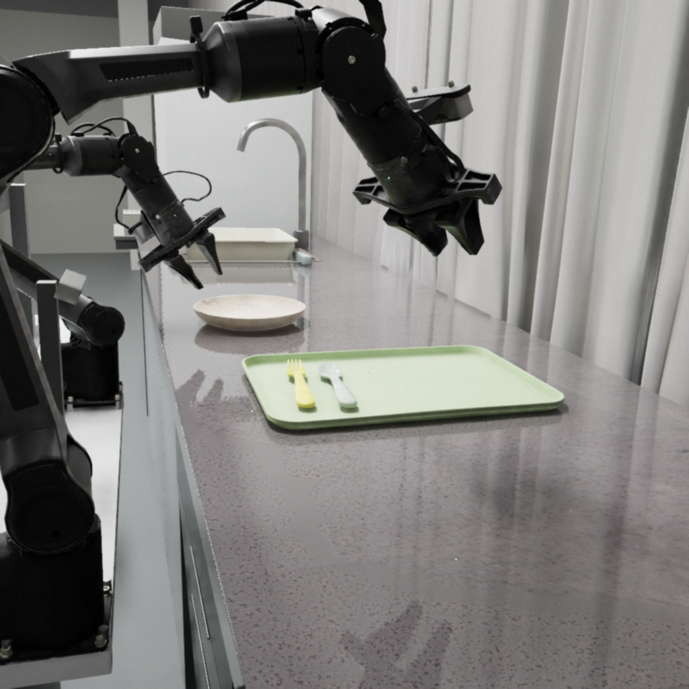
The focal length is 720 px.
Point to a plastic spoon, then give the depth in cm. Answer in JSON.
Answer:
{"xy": [339, 388], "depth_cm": 88.9}

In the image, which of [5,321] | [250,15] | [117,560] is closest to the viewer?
[5,321]

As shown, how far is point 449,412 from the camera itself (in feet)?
2.726

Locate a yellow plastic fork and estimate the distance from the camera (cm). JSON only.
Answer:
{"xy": [308, 400], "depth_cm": 85.2}

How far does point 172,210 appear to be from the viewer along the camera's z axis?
3.651 ft

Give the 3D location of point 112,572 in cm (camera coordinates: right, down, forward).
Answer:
(-22.2, 21.8, 68.6)

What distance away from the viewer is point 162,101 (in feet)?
7.887

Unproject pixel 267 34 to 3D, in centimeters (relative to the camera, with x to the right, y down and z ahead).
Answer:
(-5.6, -22.6, 52.3)

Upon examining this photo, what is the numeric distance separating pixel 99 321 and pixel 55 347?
281 millimetres

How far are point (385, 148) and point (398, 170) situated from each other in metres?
0.025

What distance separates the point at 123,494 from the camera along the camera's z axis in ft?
7.612

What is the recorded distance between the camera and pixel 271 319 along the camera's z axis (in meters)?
1.181

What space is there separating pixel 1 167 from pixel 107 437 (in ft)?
2.005

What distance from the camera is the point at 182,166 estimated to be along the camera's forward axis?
7.916ft

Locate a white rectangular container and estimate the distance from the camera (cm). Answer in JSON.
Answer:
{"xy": [245, 251], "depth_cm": 190.9}

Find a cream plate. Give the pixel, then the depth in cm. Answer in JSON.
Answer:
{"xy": [269, 311], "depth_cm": 133.1}

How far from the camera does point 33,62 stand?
463mm

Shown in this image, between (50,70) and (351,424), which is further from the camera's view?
(351,424)

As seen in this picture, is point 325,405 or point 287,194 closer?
point 325,405

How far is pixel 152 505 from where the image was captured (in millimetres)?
2253

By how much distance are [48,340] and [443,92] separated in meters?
0.498
